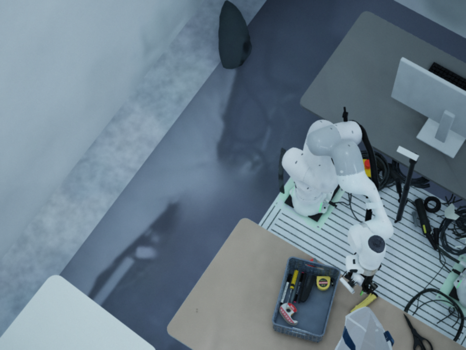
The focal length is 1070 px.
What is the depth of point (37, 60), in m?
4.697
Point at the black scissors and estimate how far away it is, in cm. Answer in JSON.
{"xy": [416, 339], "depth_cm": 438.2}
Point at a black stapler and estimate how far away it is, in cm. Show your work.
Position in the image: (304, 293)
Edges: (303, 302), (309, 275)
Span in pixels = sqrt((309 - 303)^2 + (302 - 275)^2) = 28 px
Actual span ≈ 11.7 cm
Depth = focal length * actual span / span in pixels = 1070 * 11.7 / 28 = 447.1 cm
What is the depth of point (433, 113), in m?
4.669
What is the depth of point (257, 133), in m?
5.775
